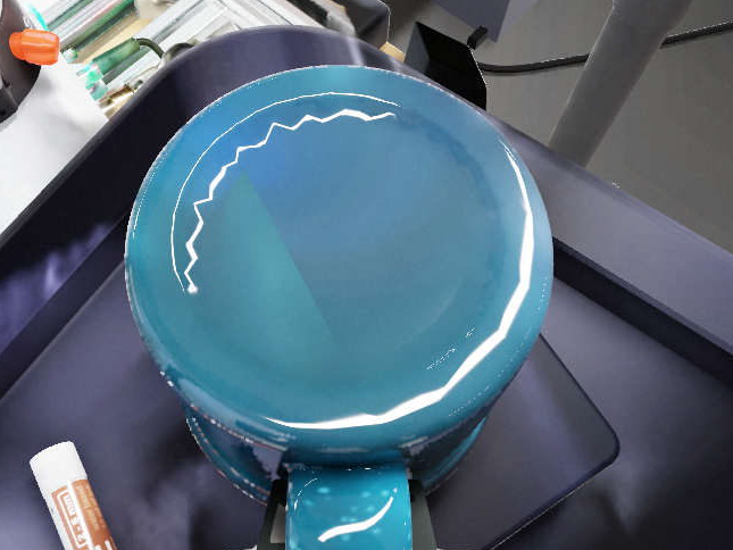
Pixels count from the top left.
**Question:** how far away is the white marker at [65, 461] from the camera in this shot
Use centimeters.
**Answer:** 30.4 cm

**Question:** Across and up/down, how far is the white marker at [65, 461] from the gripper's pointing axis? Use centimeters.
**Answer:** Left: 11.4 cm, down: 4.3 cm

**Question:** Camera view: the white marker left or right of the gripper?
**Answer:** Left

